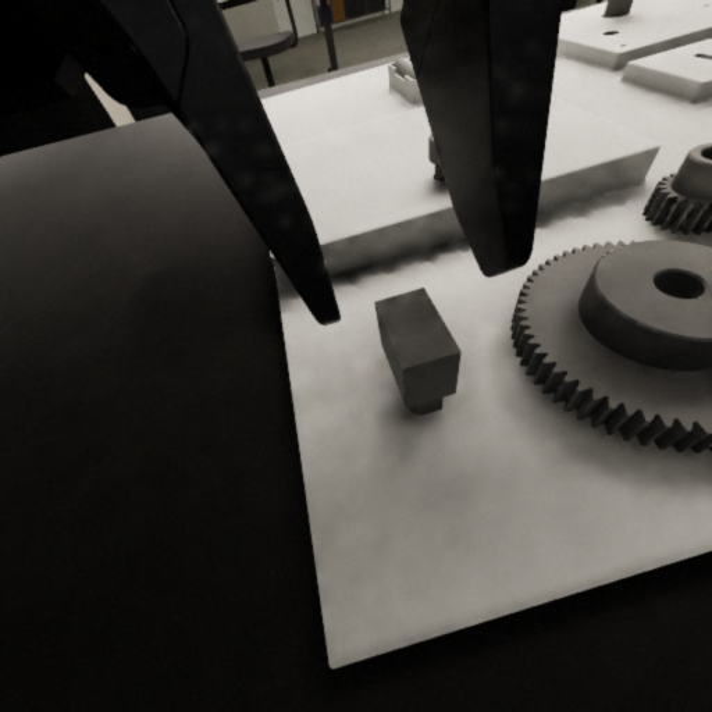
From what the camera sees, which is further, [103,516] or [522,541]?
[103,516]

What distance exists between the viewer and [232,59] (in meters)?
0.044

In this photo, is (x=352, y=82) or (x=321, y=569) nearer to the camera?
(x=321, y=569)

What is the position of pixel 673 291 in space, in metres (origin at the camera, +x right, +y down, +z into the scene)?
(0.077, -0.016, 0.081)

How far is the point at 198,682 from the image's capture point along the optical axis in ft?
0.223

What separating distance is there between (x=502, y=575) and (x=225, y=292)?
0.137 metres

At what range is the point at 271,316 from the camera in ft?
0.431

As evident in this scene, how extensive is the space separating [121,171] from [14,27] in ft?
0.745

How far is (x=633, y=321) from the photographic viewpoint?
0.234 ft

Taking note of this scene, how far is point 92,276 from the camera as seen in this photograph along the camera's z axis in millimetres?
174

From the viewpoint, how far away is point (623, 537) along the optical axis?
0.066 metres

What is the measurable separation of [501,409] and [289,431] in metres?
0.059

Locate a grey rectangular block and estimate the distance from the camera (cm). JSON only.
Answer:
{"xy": [415, 316], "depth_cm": 7.4}

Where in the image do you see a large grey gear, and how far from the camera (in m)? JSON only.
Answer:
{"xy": [583, 340], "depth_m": 0.082}

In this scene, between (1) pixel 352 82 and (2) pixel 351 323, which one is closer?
(2) pixel 351 323

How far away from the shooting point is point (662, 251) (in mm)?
82

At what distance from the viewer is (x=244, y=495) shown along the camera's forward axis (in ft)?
0.294

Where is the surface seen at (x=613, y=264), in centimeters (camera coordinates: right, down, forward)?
(6.3, -2.2, 8.2)

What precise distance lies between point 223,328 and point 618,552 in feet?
0.433
